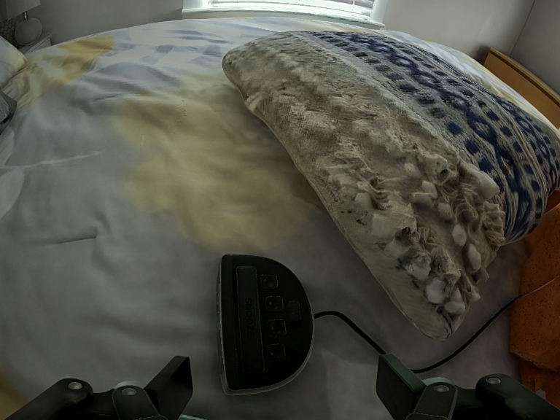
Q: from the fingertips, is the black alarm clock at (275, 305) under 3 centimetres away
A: no
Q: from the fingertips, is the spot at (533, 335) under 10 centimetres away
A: no
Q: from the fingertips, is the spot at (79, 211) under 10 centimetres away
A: no
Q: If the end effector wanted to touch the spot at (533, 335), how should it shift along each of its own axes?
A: right: 23.7 centimetres; down: 3.5 centimetres; forward: 4.4 centimetres
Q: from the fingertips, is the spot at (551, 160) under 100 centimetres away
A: yes
